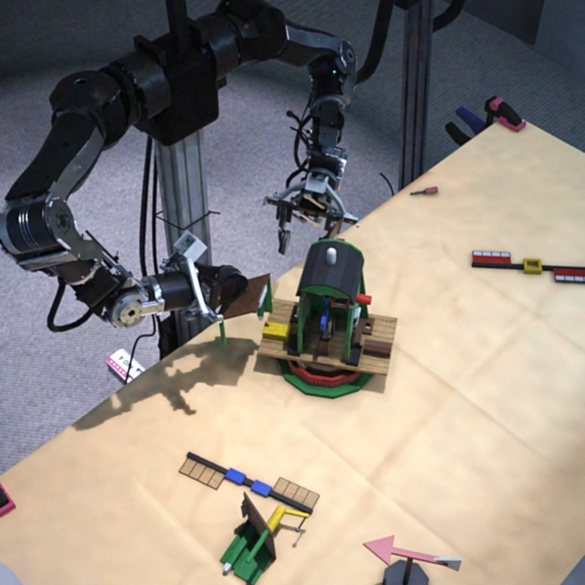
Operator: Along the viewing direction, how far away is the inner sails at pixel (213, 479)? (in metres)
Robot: 1.40 m.
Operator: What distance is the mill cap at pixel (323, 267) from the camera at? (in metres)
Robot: 1.37 m.
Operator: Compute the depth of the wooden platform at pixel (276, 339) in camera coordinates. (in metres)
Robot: 1.50 m.
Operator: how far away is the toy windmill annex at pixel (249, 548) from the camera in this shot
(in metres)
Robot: 1.33 m.
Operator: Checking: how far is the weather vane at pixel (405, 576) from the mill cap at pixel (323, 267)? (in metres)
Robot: 0.46 m.
